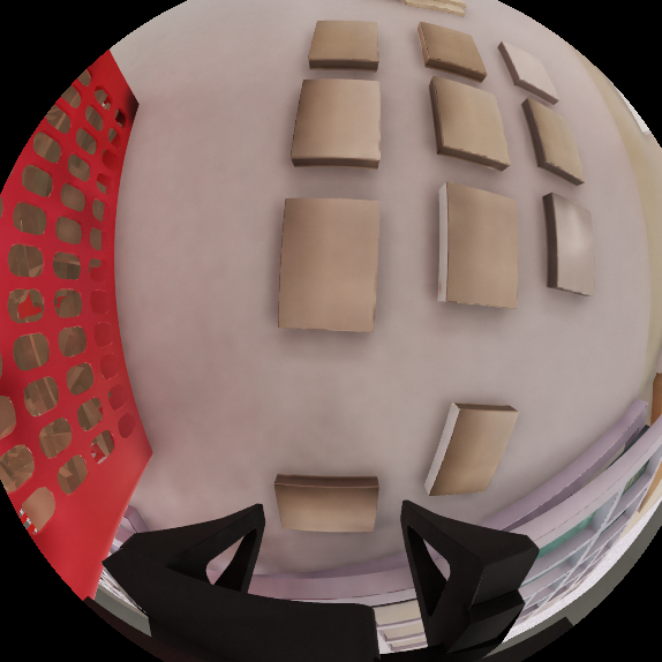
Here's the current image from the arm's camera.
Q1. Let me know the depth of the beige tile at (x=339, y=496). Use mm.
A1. 108 millimeters

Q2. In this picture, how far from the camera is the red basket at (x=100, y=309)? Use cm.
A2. 10.6 centimeters

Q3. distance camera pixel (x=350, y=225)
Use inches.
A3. 3.6 inches

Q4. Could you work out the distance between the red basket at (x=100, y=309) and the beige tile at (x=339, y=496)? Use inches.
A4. 6.6 inches

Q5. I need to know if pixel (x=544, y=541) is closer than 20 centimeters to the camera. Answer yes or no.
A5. yes

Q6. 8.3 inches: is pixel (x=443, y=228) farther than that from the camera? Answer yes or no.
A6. no

